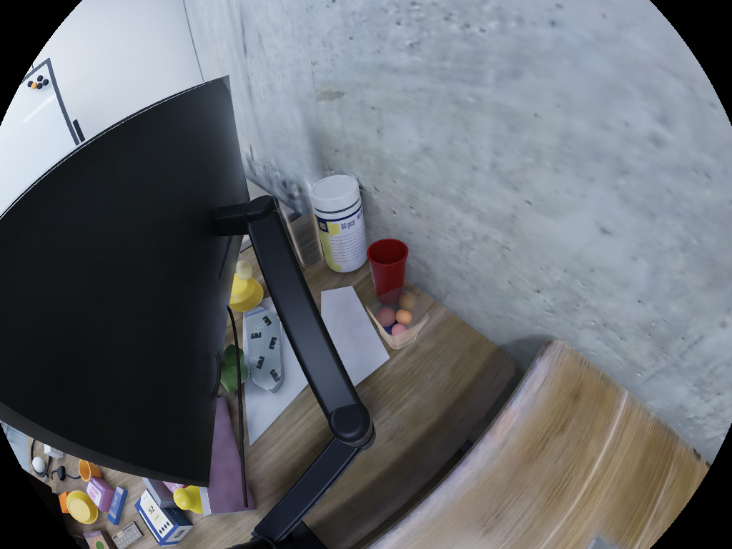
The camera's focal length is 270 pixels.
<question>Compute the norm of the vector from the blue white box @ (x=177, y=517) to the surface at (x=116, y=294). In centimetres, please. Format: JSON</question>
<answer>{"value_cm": 46.3}</answer>
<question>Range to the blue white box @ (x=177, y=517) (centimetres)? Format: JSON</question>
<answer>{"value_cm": 26.5}</answer>
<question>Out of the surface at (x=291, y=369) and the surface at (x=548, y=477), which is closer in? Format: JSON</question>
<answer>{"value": "surface at (x=548, y=477)"}</answer>
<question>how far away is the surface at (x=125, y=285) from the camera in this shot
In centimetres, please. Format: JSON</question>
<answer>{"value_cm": 16.2}</answer>
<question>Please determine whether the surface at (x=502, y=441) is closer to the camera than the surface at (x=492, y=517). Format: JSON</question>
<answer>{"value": false}</answer>
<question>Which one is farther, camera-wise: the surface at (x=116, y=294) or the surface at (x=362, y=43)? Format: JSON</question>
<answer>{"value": "surface at (x=362, y=43)"}</answer>
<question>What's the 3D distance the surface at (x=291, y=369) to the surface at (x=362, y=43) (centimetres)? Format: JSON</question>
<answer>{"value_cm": 59.8}</answer>
